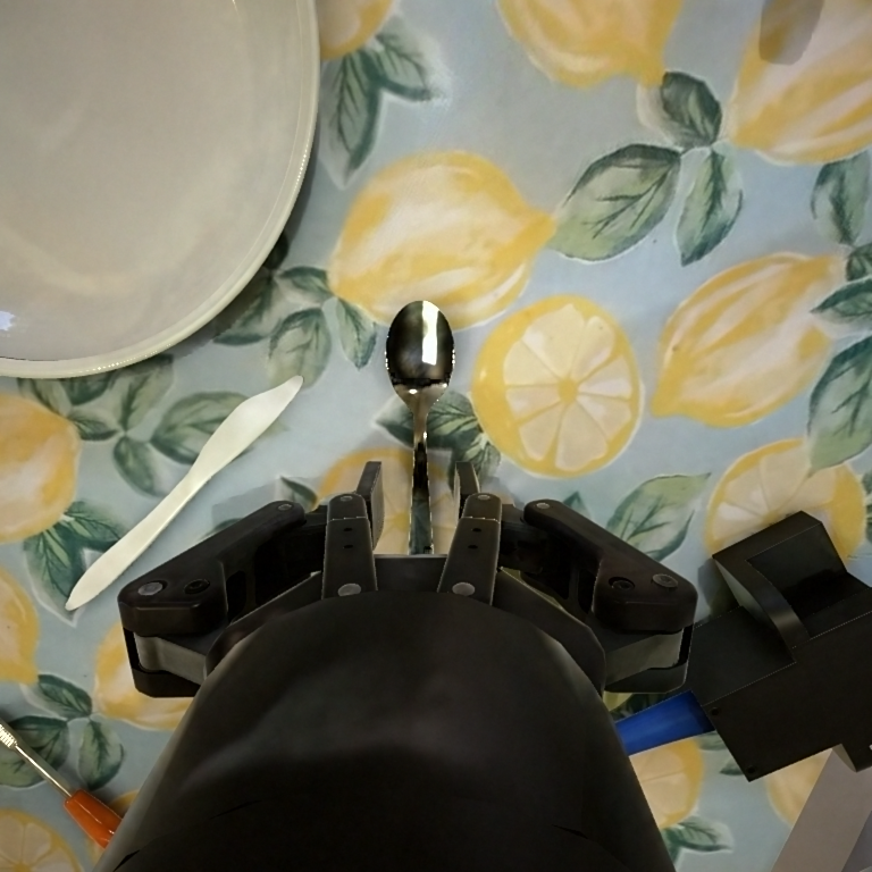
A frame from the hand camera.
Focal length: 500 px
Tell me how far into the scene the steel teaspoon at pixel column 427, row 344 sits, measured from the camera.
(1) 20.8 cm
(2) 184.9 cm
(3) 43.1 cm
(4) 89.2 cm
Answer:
1
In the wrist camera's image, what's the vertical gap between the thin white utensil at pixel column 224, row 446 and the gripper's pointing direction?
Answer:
1.2 cm up.
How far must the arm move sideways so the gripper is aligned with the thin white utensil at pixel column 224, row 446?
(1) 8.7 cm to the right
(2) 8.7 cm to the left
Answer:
2
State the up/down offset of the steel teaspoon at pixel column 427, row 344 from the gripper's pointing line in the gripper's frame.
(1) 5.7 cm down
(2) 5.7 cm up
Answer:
2
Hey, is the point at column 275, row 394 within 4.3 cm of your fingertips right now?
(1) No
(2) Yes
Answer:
1
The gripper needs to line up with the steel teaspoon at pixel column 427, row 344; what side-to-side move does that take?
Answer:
0.3 cm to the right.
